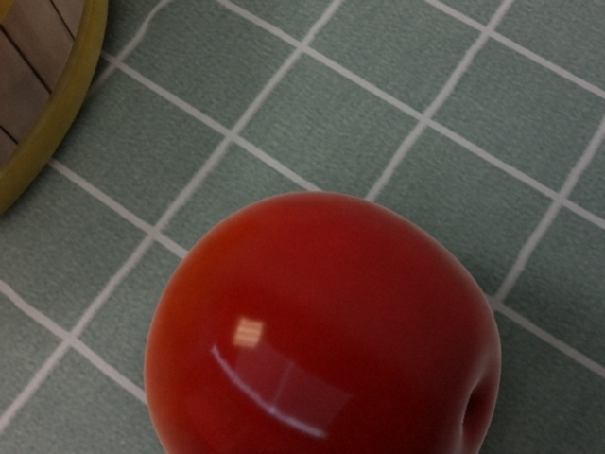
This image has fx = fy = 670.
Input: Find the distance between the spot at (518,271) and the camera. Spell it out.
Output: Eight inches
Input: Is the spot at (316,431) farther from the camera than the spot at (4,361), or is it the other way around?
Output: The spot at (4,361)
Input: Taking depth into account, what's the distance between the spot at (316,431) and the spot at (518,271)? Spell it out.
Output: Four inches
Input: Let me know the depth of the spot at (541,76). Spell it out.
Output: Eight inches
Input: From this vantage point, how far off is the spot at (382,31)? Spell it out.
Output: Nine inches
